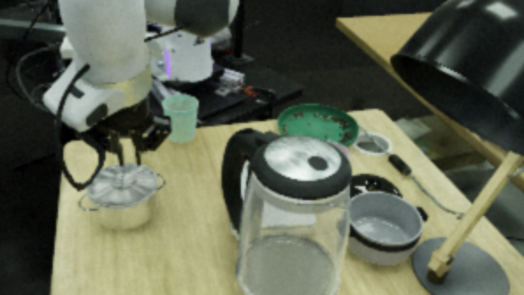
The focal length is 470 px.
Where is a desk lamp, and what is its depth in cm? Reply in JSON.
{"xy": [509, 35], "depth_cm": 33.8}
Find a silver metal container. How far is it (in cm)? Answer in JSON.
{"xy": [113, 215], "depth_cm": 77.6}
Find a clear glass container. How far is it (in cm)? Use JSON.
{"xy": [301, 292], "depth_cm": 61.6}
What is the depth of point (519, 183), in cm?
113.1
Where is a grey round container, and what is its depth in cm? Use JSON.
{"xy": [398, 230], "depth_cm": 82.7}
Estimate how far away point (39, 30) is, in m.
0.774
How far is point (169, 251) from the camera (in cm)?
76.9
